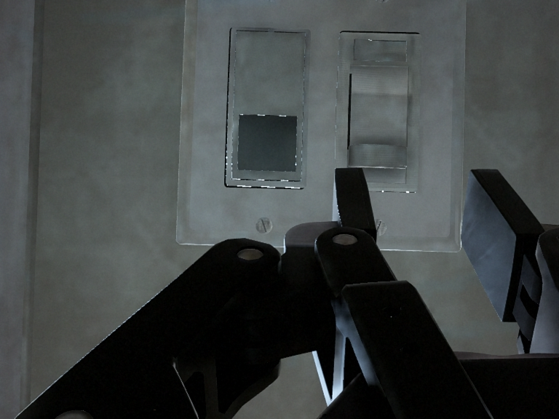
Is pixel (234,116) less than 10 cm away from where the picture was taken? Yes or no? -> no
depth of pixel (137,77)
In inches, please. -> approximately 10.8 in
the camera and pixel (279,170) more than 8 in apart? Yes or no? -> yes
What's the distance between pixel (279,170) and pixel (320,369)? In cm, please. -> approximately 14.7 cm
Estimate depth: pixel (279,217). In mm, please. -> approximately 264 mm
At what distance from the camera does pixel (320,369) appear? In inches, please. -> approximately 5.0 in
